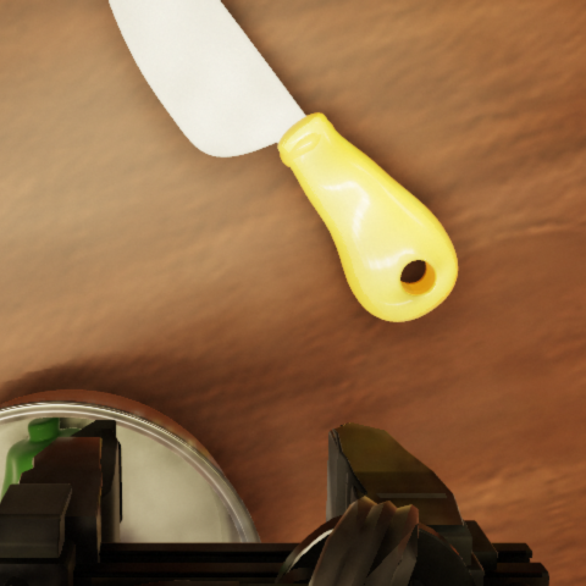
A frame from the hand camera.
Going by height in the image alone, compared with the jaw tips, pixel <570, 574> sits lower.
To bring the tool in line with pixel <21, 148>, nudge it left.
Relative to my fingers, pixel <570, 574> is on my right.
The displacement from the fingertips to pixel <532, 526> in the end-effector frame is 85 millimetres right, 34 millimetres down and 47 millimetres forward.
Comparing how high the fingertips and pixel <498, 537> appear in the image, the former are higher.
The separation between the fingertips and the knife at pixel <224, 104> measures 86 millimetres.
